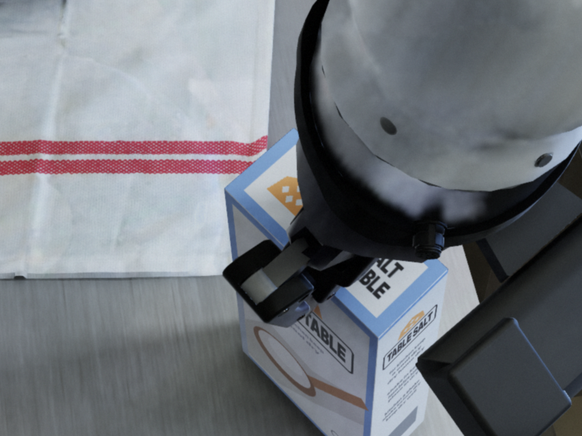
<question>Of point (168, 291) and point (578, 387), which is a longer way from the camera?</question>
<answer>Point (168, 291).</answer>
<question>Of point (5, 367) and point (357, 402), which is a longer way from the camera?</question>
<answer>Point (5, 367).</answer>
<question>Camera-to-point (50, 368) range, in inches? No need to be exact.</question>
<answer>30 inches.</answer>
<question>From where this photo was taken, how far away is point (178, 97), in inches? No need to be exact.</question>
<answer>34 inches.</answer>
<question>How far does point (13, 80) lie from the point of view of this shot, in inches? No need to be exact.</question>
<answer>34 inches.</answer>
